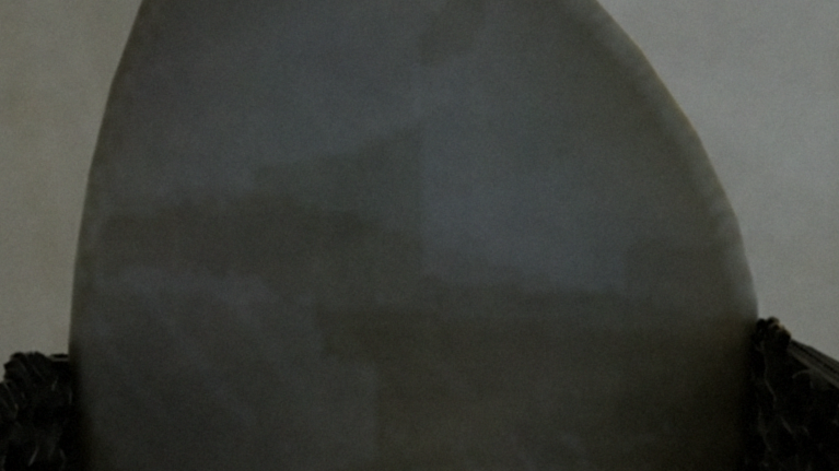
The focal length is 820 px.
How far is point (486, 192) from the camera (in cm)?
9.0
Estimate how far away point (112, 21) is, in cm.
21.1
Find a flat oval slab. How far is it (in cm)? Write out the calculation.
Position in the image: (484, 365)
Edges: (70, 309), (759, 309)
Size in pixels = 759 − 70 = 689 px
Real size ≈ 7.8 cm
Depth = focal length × real size ÷ size in pixels = 820 × 7.8 ÷ 689 = 9.3 cm
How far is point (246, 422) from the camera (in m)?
0.095
